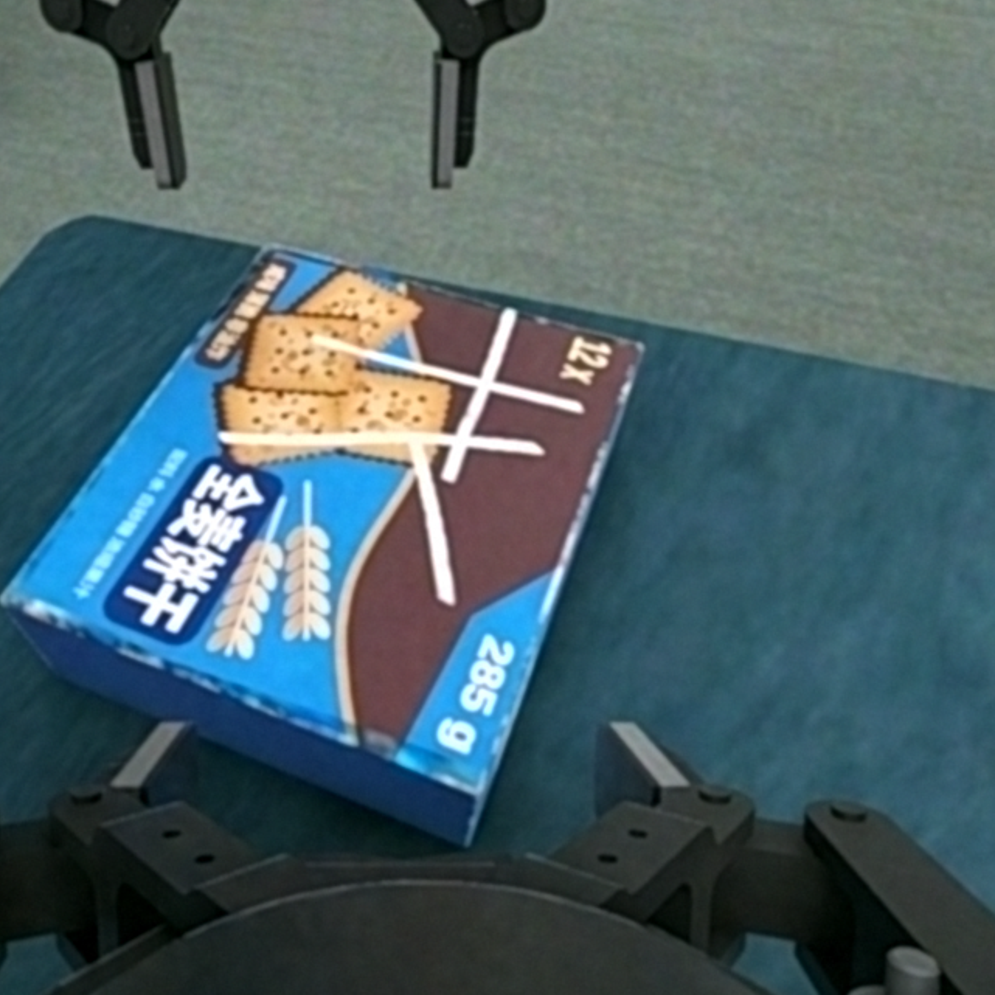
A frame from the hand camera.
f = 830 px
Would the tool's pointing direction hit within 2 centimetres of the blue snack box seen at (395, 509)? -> no
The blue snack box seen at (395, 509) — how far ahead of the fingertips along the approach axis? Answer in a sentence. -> Along the tool axis, the blue snack box seen at (395, 509) sits beyond the tool tip by 6.7 centimetres.
